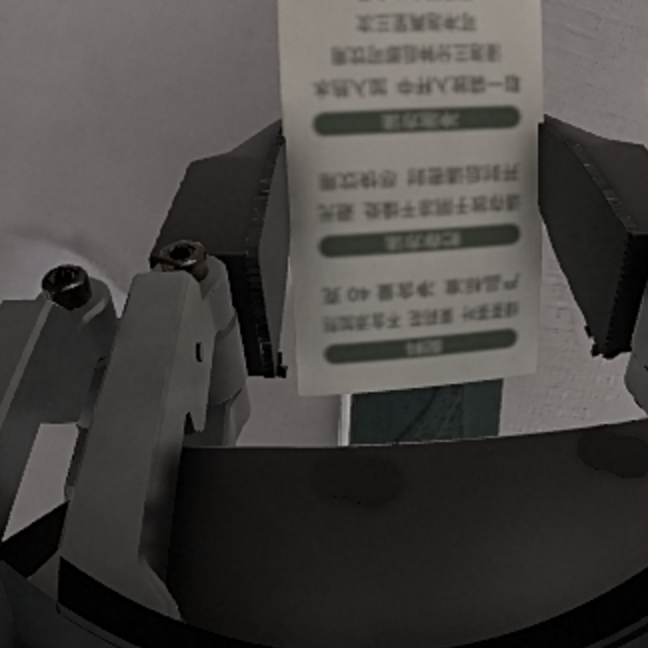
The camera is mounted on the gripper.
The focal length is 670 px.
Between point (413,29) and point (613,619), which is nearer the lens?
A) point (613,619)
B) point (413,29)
A

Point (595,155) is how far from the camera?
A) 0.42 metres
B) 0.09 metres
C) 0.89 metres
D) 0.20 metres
B

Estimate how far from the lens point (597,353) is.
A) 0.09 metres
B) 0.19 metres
A

